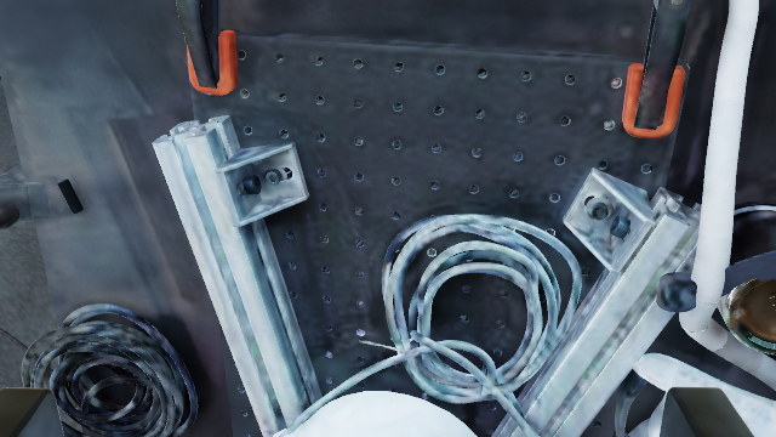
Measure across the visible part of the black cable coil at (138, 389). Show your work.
Actual size ~ 14.4 cm
Opposite edges: (52, 330), (191, 425)
Size in pixels = sqrt((191 - 52)**2 + (425 - 330)**2) = 168 px
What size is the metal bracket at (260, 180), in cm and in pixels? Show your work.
Actual size ~ 5.3 cm
Opposite edges: (224, 193), (301, 167)
Size in pixels = sqrt((301 - 224)**2 + (193 - 167)**2) = 81 px
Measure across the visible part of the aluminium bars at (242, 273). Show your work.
Actual size ~ 5.3 cm
Opposite edges: (206, 287), (277, 260)
Size in pixels = sqrt((277 - 206)**2 + (287 - 260)**2) = 76 px
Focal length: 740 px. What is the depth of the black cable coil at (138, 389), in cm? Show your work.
Depth = focal length * actual size / size in pixels = 740 * 14.4 / 168 = 63.4 cm
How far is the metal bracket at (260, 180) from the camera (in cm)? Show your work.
Depth = focal length * actual size / size in pixels = 740 * 5.3 / 81 = 48.4 cm
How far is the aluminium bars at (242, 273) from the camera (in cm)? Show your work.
Depth = focal length * actual size / size in pixels = 740 * 5.3 / 76 = 51.6 cm
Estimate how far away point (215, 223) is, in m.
0.483
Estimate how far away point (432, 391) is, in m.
0.525
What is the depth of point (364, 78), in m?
0.455
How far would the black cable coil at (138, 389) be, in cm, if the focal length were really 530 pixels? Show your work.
Depth = focal length * actual size / size in pixels = 530 * 14.4 / 168 = 45.4 cm
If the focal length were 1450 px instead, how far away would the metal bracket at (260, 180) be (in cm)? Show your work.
Depth = focal length * actual size / size in pixels = 1450 * 5.3 / 81 = 94.9 cm
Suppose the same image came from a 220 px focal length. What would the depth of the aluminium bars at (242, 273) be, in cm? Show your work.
Depth = focal length * actual size / size in pixels = 220 * 5.3 / 76 = 15.3 cm
